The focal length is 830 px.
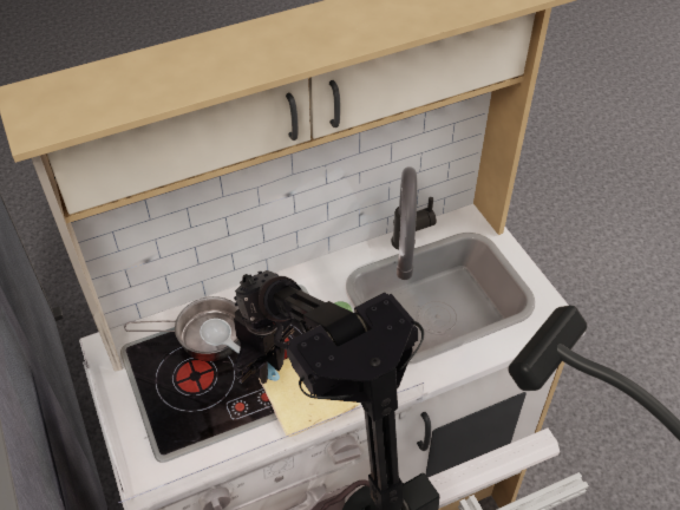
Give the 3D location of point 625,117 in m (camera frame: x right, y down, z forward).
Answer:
(0.835, -0.403, 2.450)

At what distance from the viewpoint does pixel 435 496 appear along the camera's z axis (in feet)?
2.79

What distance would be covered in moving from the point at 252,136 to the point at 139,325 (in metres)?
0.38

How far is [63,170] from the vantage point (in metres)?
0.86

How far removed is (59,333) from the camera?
1.95m

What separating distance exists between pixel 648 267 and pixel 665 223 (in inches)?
6.57

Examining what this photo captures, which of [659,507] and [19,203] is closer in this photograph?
[659,507]

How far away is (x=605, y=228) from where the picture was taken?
216.1 cm

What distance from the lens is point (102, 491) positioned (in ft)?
5.44

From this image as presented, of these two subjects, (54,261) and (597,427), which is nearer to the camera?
(597,427)

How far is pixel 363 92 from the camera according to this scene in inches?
38.19

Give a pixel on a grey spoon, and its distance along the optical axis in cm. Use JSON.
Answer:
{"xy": [214, 334], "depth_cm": 109.7}

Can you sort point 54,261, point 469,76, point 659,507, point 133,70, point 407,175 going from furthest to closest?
point 54,261 → point 659,507 → point 407,175 → point 469,76 → point 133,70

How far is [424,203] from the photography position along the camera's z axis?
127.5 cm

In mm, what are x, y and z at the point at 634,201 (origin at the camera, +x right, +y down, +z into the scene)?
(783, -143, 2225)

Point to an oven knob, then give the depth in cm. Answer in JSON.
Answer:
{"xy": [339, 451], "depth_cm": 109.9}

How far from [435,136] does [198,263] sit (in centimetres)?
37.9

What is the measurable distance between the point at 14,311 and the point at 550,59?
1.94m

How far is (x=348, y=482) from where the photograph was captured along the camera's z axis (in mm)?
1205
